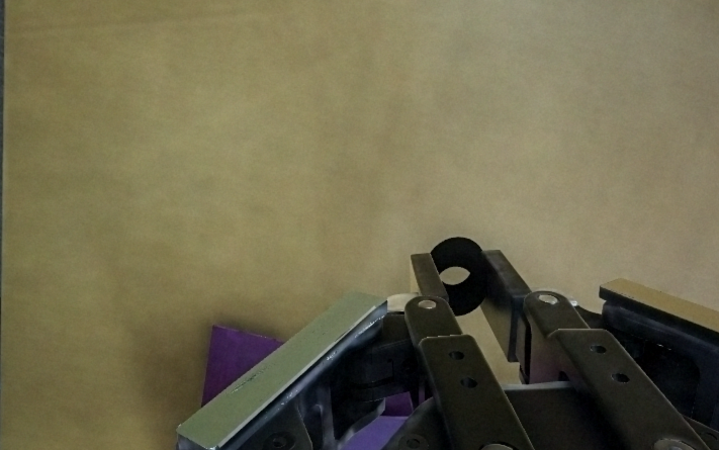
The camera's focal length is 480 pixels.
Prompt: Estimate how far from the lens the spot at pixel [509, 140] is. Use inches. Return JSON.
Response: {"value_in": 7.7}

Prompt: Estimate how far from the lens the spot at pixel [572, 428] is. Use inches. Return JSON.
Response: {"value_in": 3.3}

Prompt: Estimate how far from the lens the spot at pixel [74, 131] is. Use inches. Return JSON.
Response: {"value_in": 8.0}

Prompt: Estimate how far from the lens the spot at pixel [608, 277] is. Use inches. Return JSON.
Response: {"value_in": 8.3}

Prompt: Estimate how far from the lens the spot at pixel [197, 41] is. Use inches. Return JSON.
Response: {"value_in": 7.5}

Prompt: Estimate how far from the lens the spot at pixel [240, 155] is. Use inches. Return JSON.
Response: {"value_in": 8.0}

